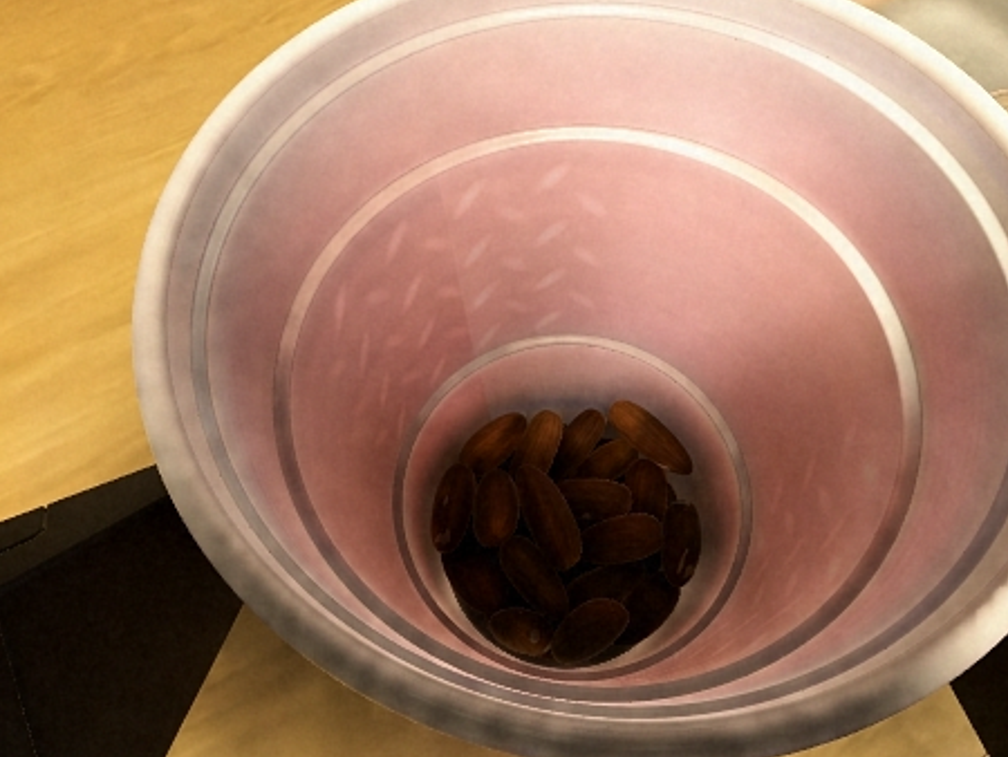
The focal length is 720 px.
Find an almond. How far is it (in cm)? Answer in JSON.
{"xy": [547, 518], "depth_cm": 15.1}
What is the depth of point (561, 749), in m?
0.050
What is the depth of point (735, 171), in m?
0.112
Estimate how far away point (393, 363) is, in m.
0.133
